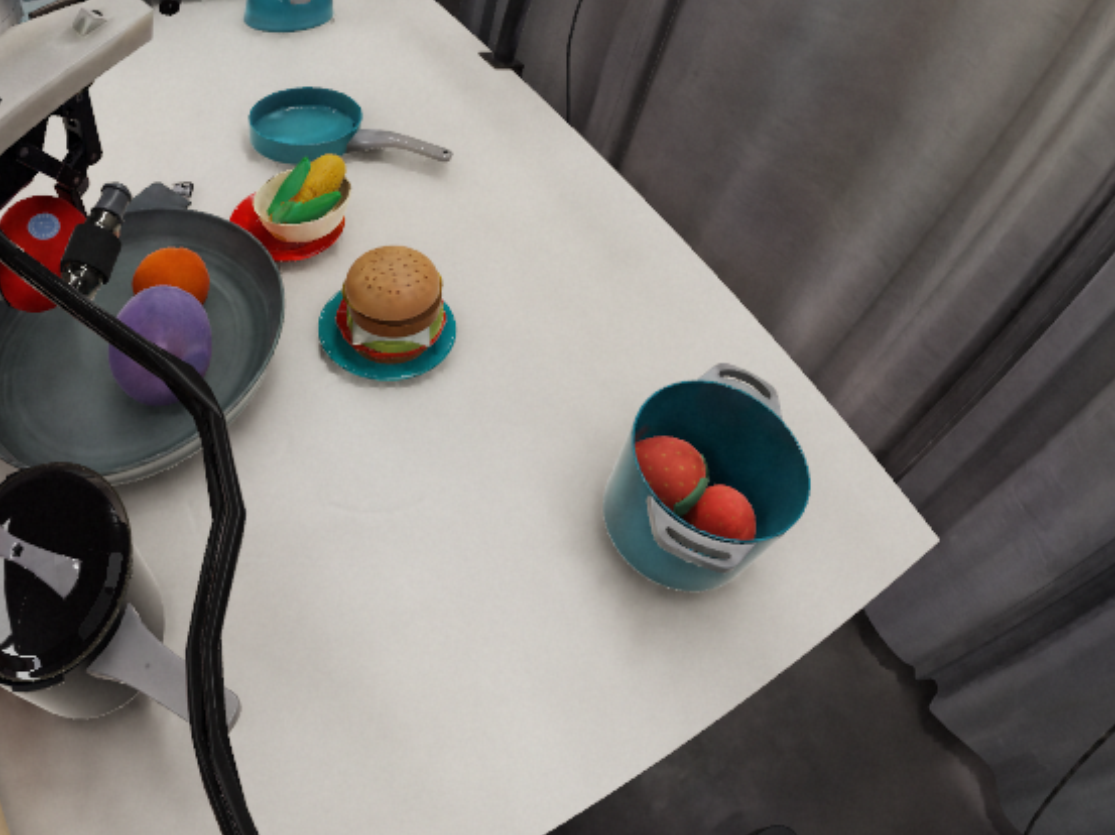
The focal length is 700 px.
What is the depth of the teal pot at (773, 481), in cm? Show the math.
True size ≈ 13.2 cm
Edge pixels: (604, 525), (797, 439)
Apparent size = √((797 − 604)² + (525 − 439)²) = 211 px
Depth = focal length × true size / apparent size = 700 × 13.2 / 211 = 43.8 cm
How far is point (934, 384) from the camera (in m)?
1.048
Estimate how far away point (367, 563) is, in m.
0.390
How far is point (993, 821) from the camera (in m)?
1.175
